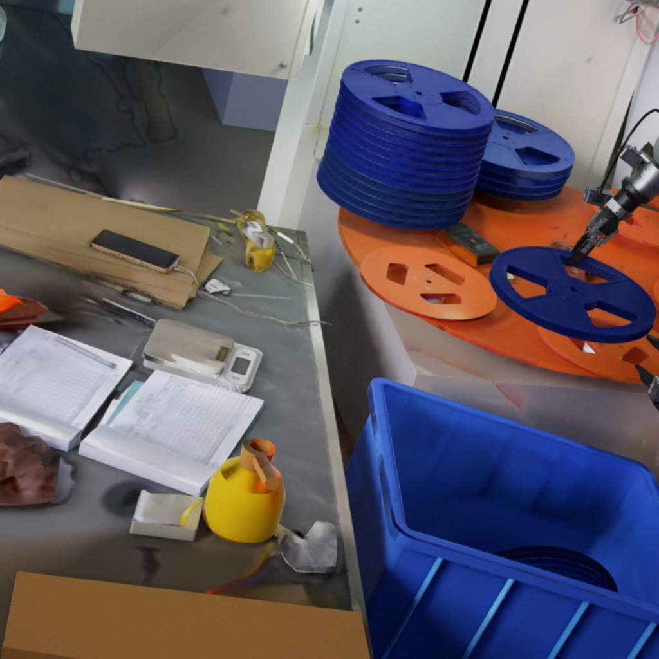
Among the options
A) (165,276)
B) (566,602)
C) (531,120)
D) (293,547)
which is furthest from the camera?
(531,120)

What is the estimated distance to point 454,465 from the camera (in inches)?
134.50

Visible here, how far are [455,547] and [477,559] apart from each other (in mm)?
41

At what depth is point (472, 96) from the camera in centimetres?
387.2

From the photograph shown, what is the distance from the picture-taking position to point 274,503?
9.260 feet

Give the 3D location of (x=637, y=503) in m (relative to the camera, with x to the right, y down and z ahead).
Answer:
(0.585, 0.331, 3.423)

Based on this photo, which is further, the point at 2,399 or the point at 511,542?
the point at 511,542

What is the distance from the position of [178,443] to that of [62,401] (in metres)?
0.211

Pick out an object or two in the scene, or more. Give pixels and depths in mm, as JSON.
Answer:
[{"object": "white record book", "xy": [156, 436], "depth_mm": 3020}, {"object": "blue spool", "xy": [380, 90], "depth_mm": 3734}, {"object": "orange disc", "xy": [419, 298], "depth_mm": 3498}]

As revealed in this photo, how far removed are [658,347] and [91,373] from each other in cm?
102.5

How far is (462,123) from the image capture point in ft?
12.087

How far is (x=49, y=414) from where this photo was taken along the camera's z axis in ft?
9.840

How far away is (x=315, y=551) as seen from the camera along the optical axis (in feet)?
9.328

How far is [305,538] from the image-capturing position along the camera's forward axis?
285.9 cm

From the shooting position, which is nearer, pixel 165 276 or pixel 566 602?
pixel 566 602

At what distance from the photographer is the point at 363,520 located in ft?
10.436

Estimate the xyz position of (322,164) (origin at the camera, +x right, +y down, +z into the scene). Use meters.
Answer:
(-0.014, -0.351, 3.834)

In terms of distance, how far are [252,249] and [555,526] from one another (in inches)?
32.11
